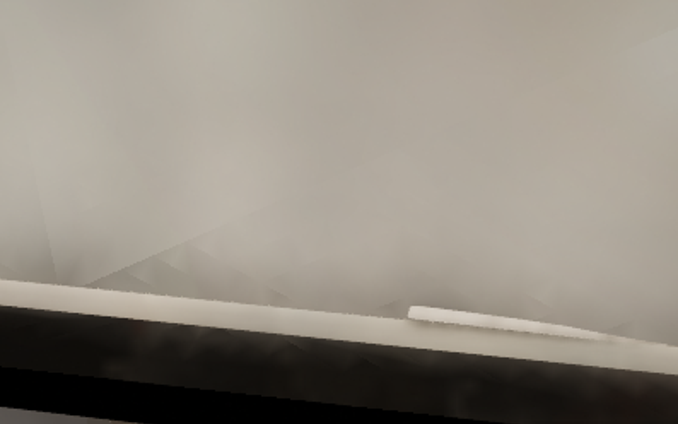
Input: Say the depth of the spot at (250, 217). Answer in centimeters.
Output: 105.5
Input: At what distance from the camera does the spot at (639, 394) appear in centimeters?
Output: 98.0
Input: the depth at the spot at (219, 404) in centimeters?
Output: 102.3
